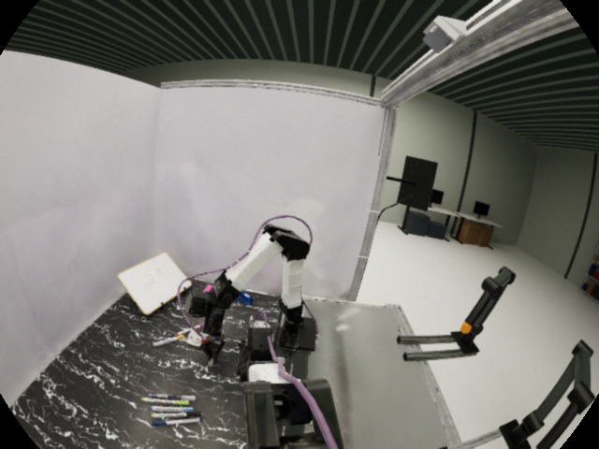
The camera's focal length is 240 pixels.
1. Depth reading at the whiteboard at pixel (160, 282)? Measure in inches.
34.7 inches
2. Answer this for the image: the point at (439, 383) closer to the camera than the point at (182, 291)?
no
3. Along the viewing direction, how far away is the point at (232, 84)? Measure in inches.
34.6 inches
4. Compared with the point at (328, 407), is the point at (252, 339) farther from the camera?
yes
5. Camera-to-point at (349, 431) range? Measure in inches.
18.4 inches
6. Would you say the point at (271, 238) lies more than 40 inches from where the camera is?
no
